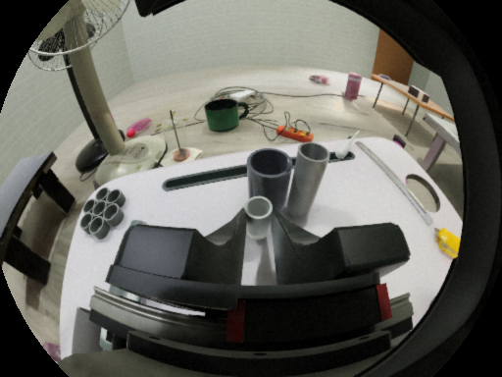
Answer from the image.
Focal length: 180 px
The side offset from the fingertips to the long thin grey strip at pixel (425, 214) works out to 9.5 inches right.
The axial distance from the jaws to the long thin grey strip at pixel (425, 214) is 0.2 inches.
